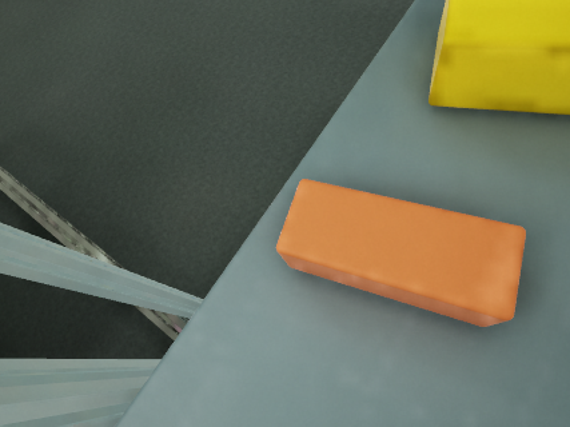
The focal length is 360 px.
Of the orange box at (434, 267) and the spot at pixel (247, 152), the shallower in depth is the orange box at (434, 267).
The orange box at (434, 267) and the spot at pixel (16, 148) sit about 1489 millimetres from each other.
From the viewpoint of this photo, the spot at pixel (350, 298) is 186 millimetres away.
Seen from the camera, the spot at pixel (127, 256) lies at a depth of 974 millimetres.
